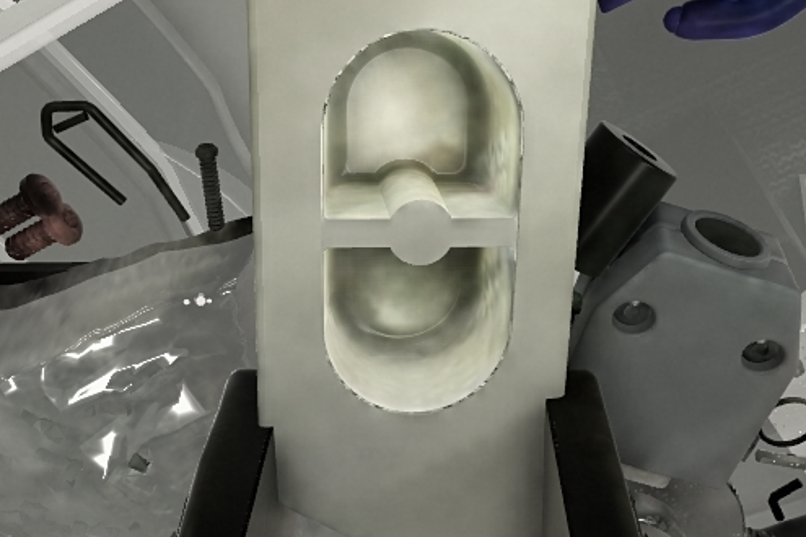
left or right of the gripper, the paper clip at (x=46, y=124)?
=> The answer is left.
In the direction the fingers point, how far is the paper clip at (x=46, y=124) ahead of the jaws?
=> Around 20 mm forward.
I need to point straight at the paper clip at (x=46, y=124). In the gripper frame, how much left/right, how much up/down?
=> Move the gripper 48 mm left and 33 mm up.
